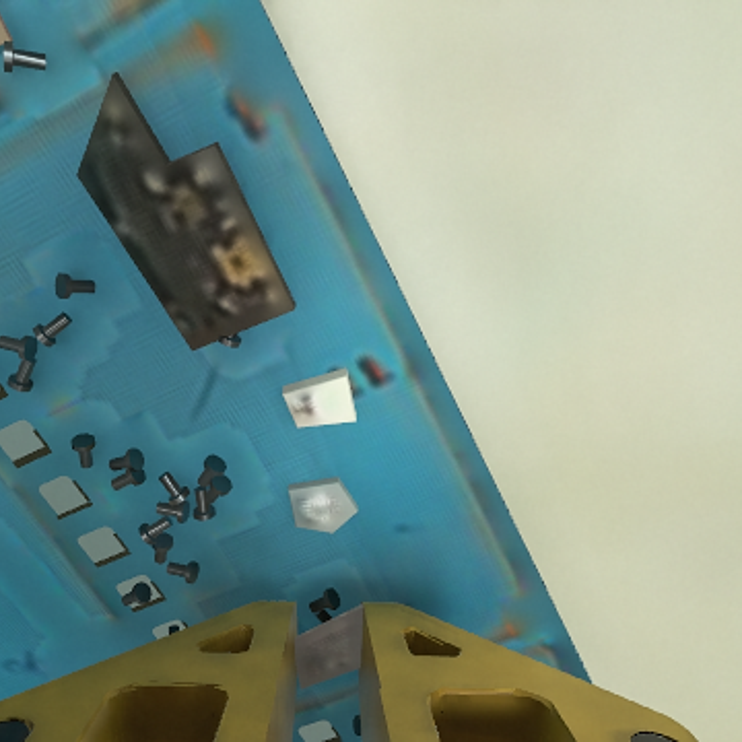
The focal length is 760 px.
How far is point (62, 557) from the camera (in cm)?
9.9
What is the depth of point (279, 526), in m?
0.096
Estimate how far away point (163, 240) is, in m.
0.077
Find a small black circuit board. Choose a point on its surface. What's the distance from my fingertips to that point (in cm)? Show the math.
Where the fingertips would meet: pixel (328, 635), depth ~ 9.4 cm
Small black circuit board: pixel (178, 207), depth ~ 7.6 cm
Forward = object depth - fingertip depth = 7.6 - 9.4 = -1.8 cm
Right of the fingertips ~ -1.5 cm
Down from the fingertips ~ -4.9 cm
Distance = sqrt(forward**2 + right**2 + down**2) = sqrt((-1.8)**2 + (-1.5)**2 + (-4.9)**2) = 5.4 cm
